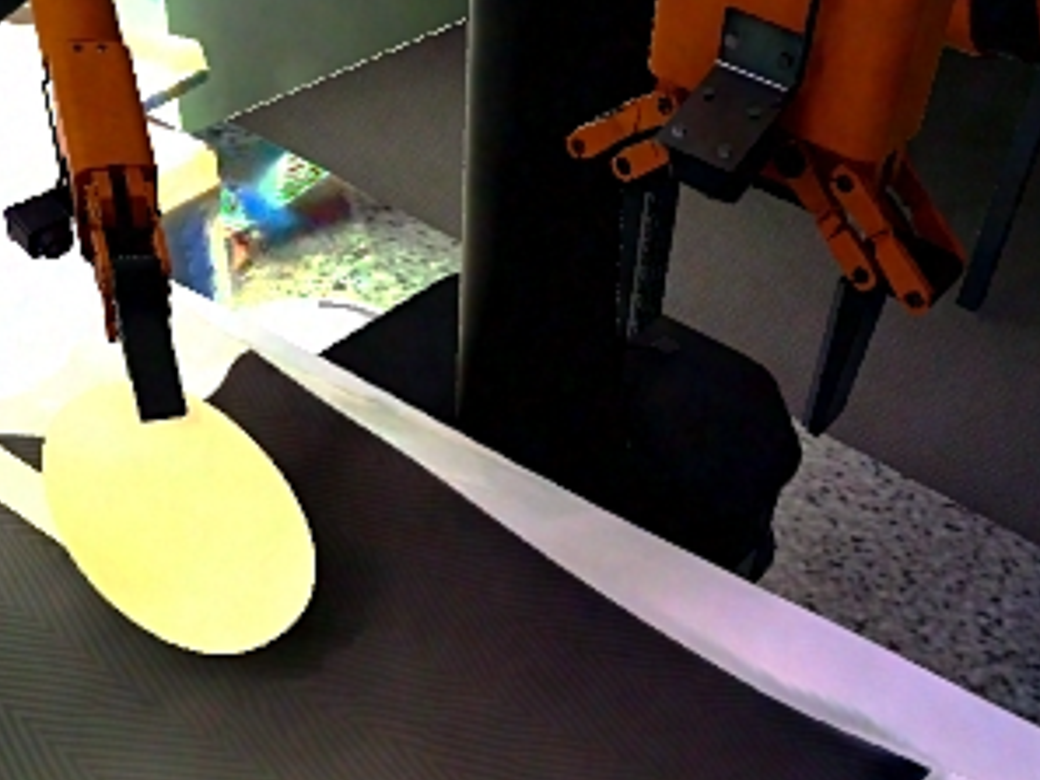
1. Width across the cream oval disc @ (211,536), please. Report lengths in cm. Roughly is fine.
10cm.
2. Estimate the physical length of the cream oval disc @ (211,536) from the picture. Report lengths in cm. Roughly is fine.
15cm.
